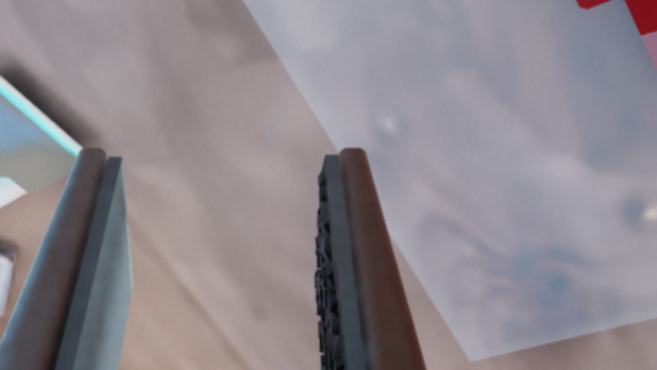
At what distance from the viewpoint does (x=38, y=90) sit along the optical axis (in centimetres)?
16.9

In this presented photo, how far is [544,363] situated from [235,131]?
8.7cm

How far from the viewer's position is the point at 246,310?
208 mm

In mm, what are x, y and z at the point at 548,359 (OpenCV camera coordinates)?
(45, 36, 212)

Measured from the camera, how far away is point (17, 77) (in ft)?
0.55

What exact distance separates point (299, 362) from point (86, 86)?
8.3cm

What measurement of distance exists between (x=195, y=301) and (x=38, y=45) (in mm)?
68

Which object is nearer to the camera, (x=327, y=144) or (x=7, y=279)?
(x=327, y=144)

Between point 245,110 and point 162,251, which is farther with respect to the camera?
point 162,251

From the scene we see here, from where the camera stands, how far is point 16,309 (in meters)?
0.12

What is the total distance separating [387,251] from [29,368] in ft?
0.15

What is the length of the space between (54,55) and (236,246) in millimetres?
53

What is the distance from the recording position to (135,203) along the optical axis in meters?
0.19

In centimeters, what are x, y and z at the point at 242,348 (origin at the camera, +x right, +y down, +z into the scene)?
(-1.9, 3.5, 21.7)

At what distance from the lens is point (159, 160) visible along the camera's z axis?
178mm

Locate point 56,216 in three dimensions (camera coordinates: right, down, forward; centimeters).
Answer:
(-3.6, 0.4, 13.1)

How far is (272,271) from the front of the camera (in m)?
0.20

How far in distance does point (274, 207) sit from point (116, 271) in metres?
0.05

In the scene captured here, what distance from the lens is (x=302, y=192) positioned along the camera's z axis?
7.16 inches

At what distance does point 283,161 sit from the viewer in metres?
0.18
